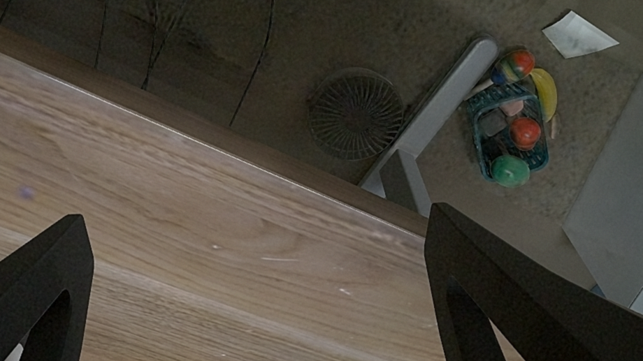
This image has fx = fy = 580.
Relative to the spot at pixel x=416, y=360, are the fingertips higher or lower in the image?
higher

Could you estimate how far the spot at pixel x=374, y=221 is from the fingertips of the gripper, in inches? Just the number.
9.3

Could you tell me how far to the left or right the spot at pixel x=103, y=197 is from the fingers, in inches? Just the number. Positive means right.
-3.5

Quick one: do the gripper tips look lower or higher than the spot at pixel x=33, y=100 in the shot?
lower

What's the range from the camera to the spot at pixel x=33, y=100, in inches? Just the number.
11.5

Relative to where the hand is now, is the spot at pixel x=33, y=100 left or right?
left

